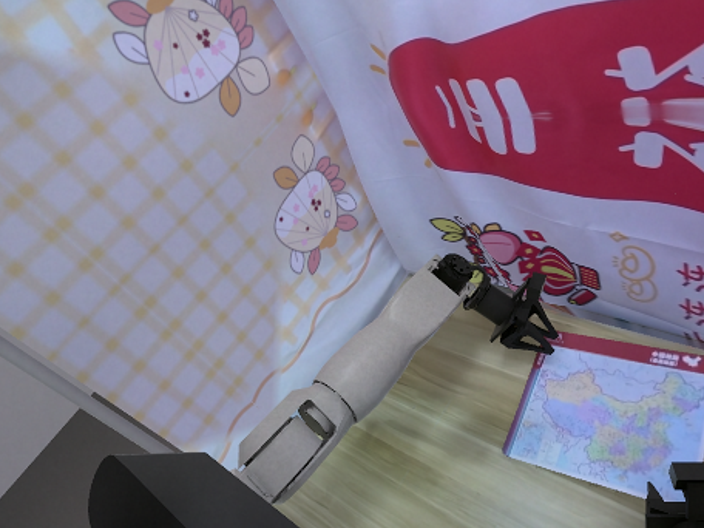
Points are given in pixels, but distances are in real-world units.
Q1. Find the distance between the spot at (x=240, y=371) and the spot at (x=655, y=165). Reply in plain English.
A1. Approximately 0.773 meters.

Q2. For the spot at (x=198, y=68) and the spot at (x=8, y=198), how much farther from the camera is the first? Reply in plain English.
A2. That's about 0.140 meters.

Q3. How far away from the viewer does the spot at (x=524, y=40) sit? Reply in plain English.
A3. I'd say 0.695 meters.

